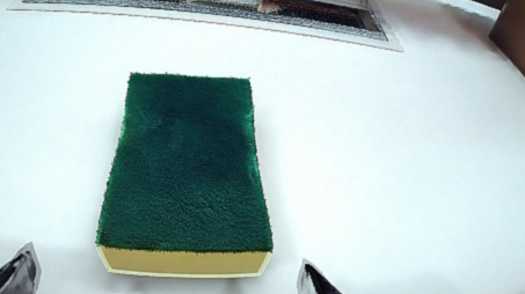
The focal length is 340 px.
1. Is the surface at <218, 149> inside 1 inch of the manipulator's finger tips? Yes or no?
no
